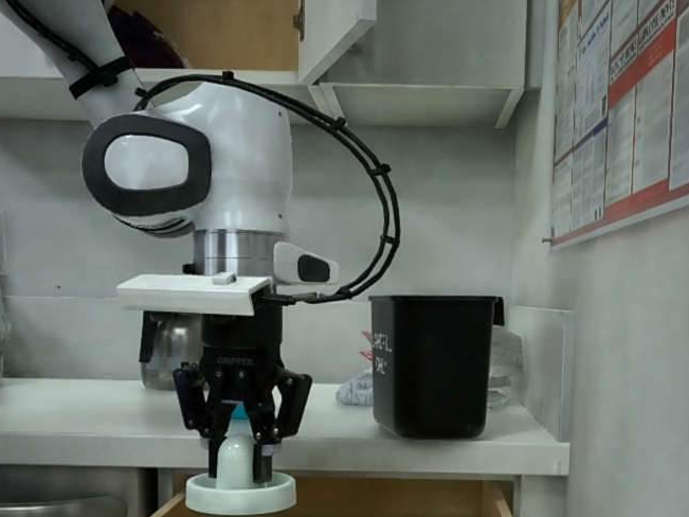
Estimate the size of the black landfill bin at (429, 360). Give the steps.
True size ≈ 16.4 cm
Edge pixels: (436, 295), (436, 439)
Apparent size = 439 − 295 = 144 px
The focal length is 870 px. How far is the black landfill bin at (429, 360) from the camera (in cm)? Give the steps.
Depth = focal length × true size ÷ apparent size = 870 × 16.4 ÷ 144 = 99.1 cm
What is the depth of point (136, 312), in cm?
162.2
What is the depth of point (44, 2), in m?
0.77
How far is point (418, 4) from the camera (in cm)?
126.4
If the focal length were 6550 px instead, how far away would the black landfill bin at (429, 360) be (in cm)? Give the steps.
Depth = focal length × true size ÷ apparent size = 6550 × 16.4 ÷ 144 = 746.0 cm
